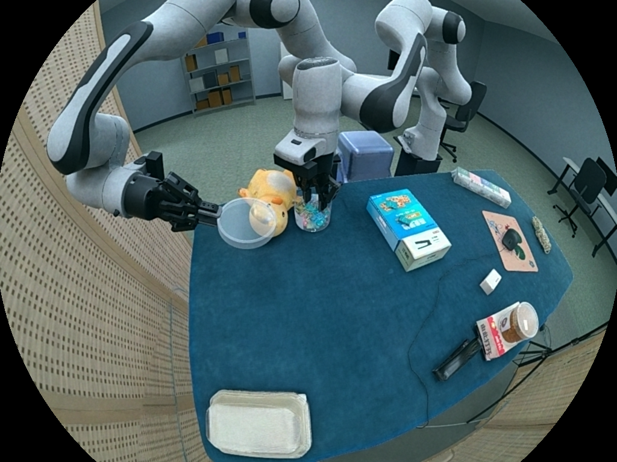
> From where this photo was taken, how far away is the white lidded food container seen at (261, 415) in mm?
242
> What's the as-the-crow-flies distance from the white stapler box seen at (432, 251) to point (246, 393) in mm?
493
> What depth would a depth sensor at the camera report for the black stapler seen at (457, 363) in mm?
291
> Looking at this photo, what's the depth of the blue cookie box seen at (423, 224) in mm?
504
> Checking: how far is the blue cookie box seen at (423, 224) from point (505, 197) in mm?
516
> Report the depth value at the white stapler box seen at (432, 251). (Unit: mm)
446
